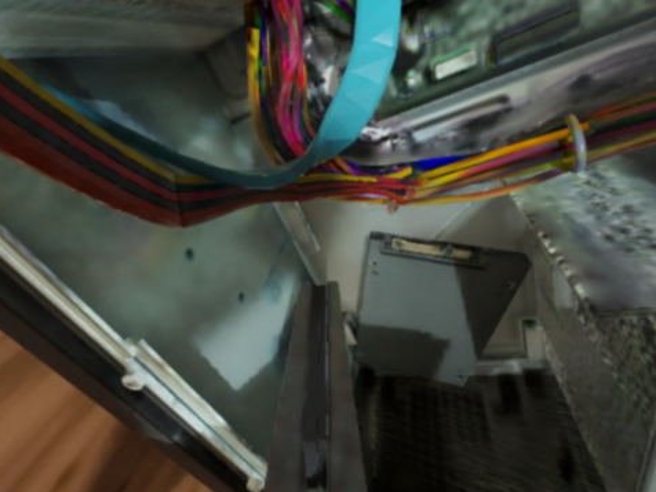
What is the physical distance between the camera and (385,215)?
13.7 cm

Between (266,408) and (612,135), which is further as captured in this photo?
(266,408)

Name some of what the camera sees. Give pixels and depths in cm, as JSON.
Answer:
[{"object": "grey solid state drive", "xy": [448, 306], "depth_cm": 14.9}]

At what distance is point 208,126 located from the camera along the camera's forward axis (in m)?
0.115

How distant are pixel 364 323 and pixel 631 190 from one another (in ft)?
0.414

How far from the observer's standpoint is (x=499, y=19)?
0.272 feet

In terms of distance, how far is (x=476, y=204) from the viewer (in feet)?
0.406

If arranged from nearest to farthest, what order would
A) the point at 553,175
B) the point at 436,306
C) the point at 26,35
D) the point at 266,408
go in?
the point at 26,35 → the point at 553,175 → the point at 266,408 → the point at 436,306

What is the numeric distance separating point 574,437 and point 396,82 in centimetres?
18.6

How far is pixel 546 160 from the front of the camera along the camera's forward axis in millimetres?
78

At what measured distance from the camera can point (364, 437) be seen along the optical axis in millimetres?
181

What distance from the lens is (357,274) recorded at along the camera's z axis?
0.529 ft

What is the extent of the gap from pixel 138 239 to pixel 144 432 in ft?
0.187

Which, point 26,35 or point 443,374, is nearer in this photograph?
point 26,35

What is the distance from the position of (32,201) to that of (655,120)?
0.468 feet

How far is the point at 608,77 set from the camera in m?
0.091

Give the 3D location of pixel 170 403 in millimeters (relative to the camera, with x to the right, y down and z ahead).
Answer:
(-43, 42, 77)

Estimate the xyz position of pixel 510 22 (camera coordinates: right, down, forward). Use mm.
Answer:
(53, -65, 83)
